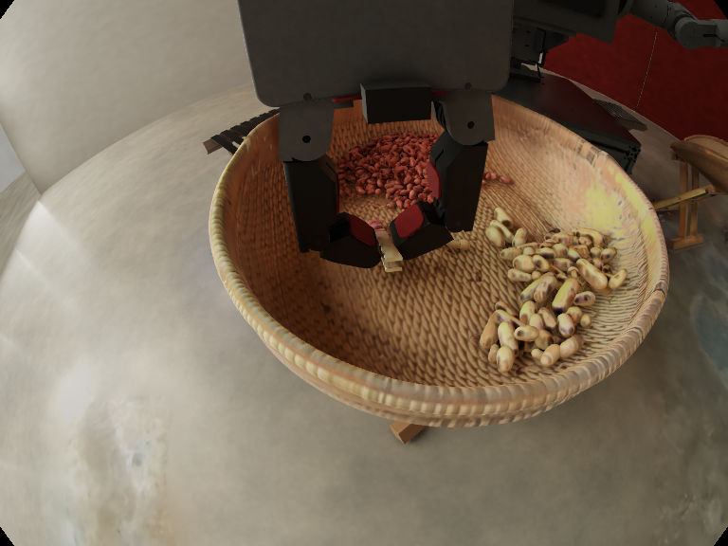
Operator: Distance of the spot at pixel x=637, y=475 from the lens? Report lengths in cm.
Robot: 37.1 centimetres
Operator: The stool seen at x=659, y=206 or the spot at pixel x=500, y=420: which one is nearer the camera?
Robot: the spot at pixel x=500, y=420
Operator: how far away is the stool seen at x=659, y=206 from the spot at pixel x=180, y=386
Report lengths in cm.
Robot: 176.4 centimetres
Operator: Work out how far the spot at pixel x=481, y=313 is from the camera's viewpoint. Report lengths in cm.
Robot: 29.3 centimetres
Operator: Does the spot at pixel x=180, y=386 appear closer to the camera than the spot at pixel x=452, y=22 in this picture?
Robot: no
